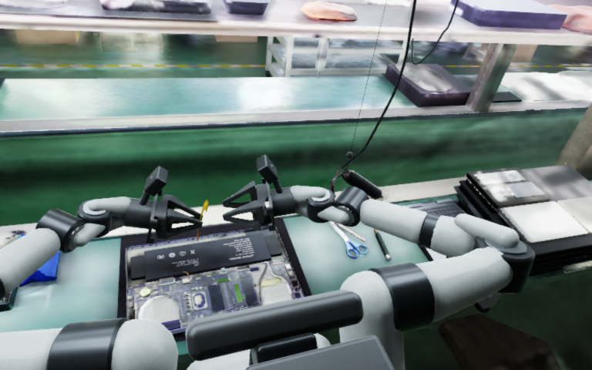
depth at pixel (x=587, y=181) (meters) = 1.24
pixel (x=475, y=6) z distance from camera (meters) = 1.01
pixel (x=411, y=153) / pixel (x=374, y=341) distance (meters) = 1.23
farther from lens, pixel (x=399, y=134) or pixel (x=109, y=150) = pixel (x=399, y=134)
